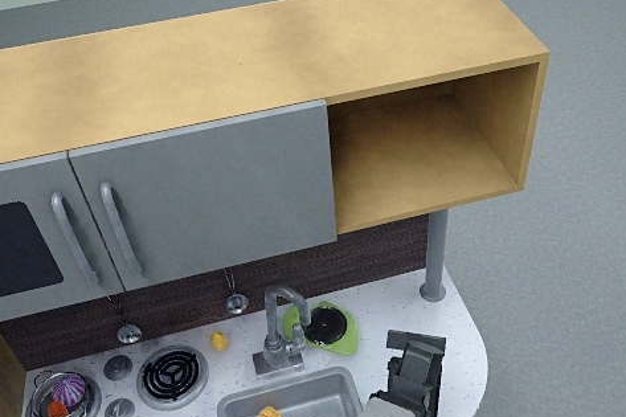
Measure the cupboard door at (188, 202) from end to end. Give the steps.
Actual size: about 28.2 cm
Edge pixels: (96, 221), (332, 173)
Size in pixels = sqrt((332 - 96)^2 + (221 - 173)^2) = 241 px
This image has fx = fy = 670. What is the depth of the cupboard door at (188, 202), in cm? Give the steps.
Depth = focal length * actual size / size in pixels = 670 * 28.2 / 241 = 78.4 cm
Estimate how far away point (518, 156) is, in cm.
92.7
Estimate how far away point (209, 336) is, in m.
1.32
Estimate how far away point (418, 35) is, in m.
0.85
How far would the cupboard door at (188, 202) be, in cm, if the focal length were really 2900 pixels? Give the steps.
Depth = focal length * actual size / size in pixels = 2900 * 28.2 / 241 = 339.3 cm
